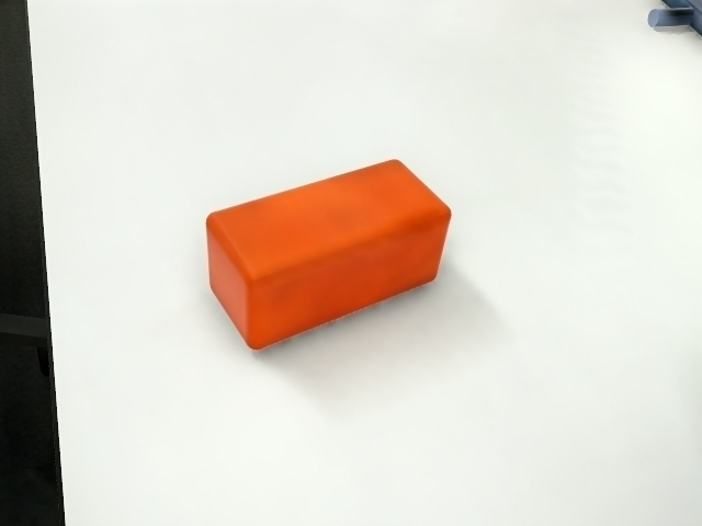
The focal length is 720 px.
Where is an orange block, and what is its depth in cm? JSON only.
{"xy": [301, 275], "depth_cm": 18.0}
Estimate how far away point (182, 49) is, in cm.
30.8
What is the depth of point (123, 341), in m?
0.192
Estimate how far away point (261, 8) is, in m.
0.344
